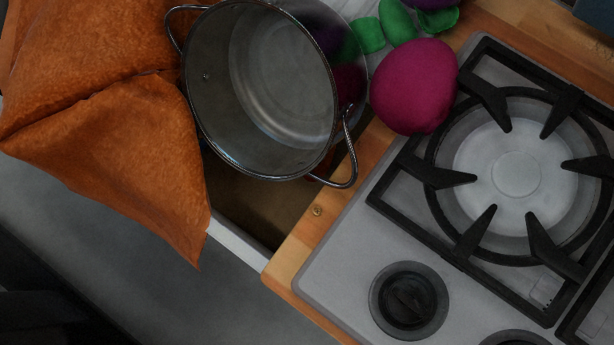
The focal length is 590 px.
Input: How far is the large pot at [248, 89] from me, looking through this camera?
Output: 482 mm
Input: Need depth of the toy vegetable at [408, 91] from the camera.
Output: 378 mm
Input: what is distance between the stove knob at [400, 291] and the large pot at [248, 89]
Output: 213 mm
Input: Find out if point [376, 139] is farther than 1000 mm from the camera
Output: no
